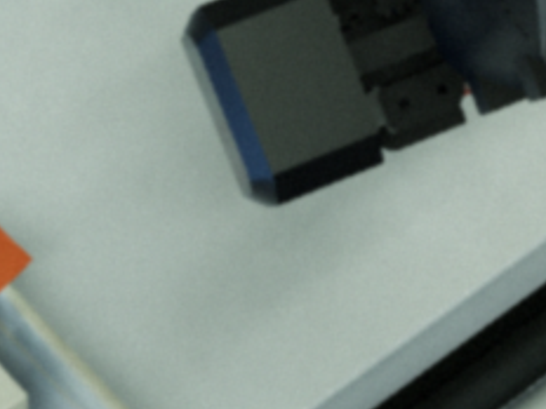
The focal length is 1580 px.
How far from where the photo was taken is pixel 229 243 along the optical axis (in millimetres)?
566

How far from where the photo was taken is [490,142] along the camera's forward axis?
22.96 inches

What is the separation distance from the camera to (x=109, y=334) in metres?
0.55

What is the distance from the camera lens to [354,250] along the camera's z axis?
1.847ft

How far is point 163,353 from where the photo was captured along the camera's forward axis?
54.5cm

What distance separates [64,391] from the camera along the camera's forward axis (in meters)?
0.51

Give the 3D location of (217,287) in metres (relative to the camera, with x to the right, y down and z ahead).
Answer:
(-0.020, 0.029, 0.557)

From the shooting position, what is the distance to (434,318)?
0.55 m

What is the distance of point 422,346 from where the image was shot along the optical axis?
22.03 inches

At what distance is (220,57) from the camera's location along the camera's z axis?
1.463ft
